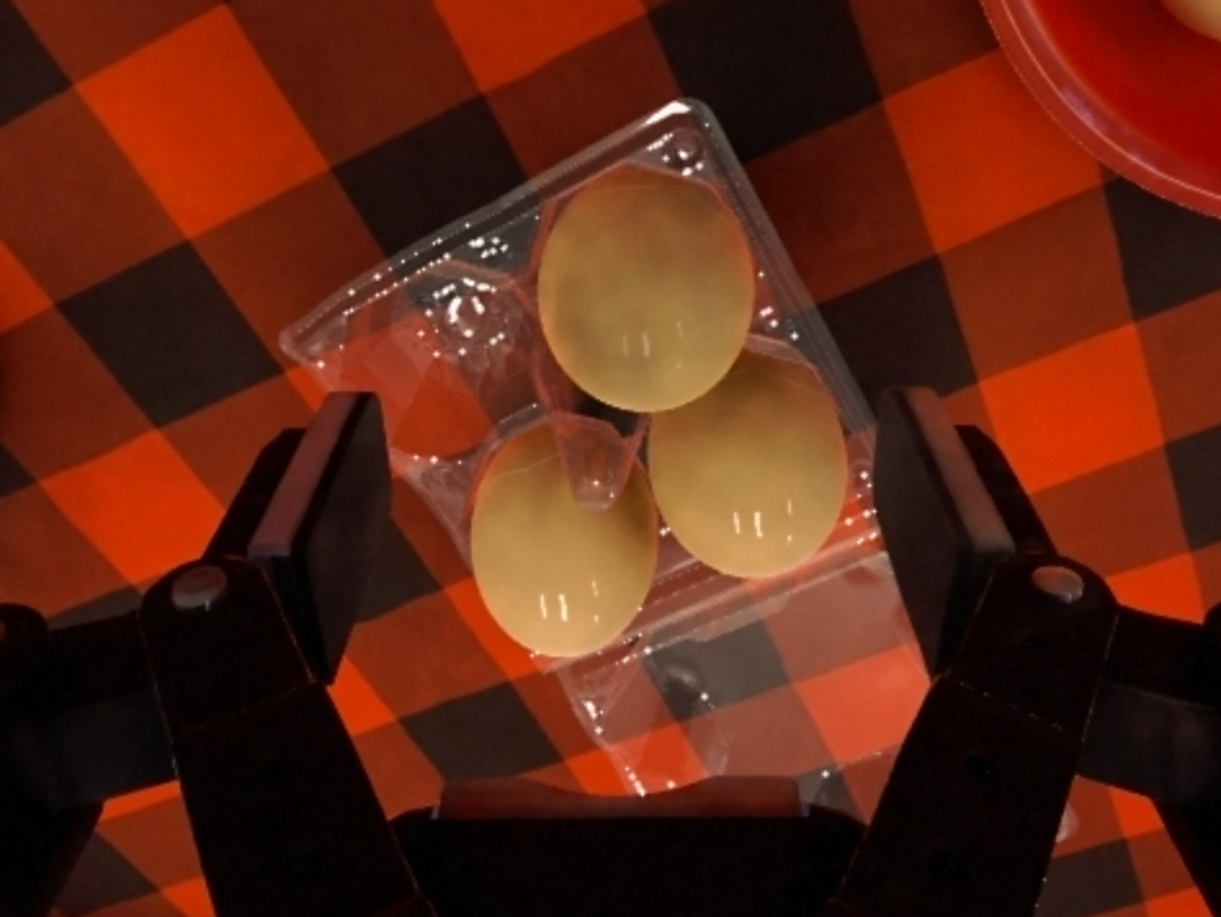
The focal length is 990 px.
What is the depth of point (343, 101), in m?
0.22
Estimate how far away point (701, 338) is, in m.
0.18
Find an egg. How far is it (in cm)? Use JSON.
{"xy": [660, 251], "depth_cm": 17.9}
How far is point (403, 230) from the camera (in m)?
0.24
